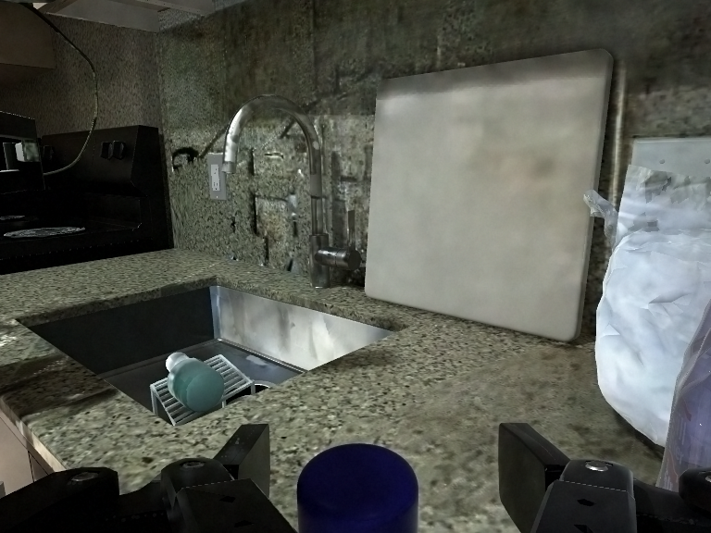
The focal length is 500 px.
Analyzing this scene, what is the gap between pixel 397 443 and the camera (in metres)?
0.45

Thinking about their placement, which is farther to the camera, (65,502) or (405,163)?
(405,163)

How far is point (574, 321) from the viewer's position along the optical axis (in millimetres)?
665

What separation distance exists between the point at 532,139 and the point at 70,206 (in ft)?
5.20

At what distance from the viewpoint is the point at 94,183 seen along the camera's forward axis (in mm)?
1522

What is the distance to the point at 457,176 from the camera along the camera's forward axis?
0.77 meters

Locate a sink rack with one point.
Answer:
[223,399]

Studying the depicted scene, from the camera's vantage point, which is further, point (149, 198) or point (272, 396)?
point (149, 198)

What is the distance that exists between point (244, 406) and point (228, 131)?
1.520ft

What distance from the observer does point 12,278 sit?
43.59 inches

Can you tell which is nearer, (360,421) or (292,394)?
(360,421)

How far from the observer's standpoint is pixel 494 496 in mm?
379

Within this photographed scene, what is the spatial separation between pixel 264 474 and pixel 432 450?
0.34 m

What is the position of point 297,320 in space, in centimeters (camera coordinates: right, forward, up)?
(-10.9, 93.9, -10.2)

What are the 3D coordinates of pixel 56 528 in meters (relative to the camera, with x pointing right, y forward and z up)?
(-0.047, 0.079, -0.041)

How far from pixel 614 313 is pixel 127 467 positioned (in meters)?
0.43

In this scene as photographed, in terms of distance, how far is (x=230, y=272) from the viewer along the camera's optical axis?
1136 millimetres

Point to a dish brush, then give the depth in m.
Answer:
(194, 388), 0.560 m

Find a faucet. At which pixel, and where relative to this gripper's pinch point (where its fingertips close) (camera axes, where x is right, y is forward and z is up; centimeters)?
(328, 254), offset (-6.0, 80.0, 7.8)

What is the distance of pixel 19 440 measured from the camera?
26.14 inches

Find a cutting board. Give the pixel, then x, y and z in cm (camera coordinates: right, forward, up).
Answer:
[461, 155], at (16.2, 76.0, 16.9)
